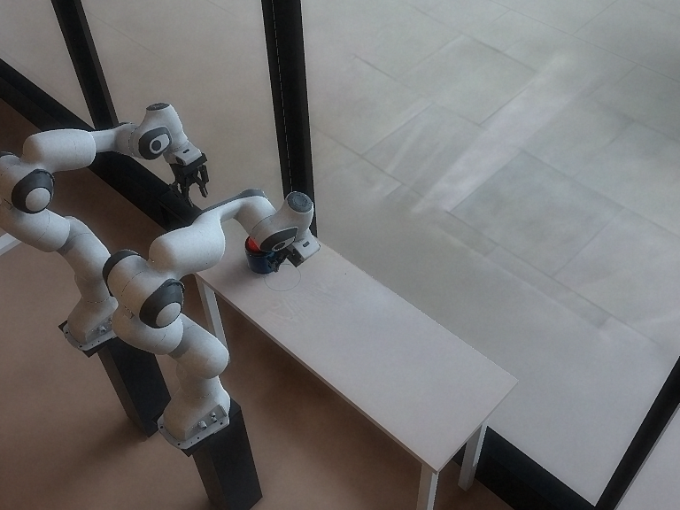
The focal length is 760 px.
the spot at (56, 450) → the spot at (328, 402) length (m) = 1.1
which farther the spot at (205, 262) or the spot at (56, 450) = spot at (56, 450)
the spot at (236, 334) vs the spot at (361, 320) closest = spot at (361, 320)
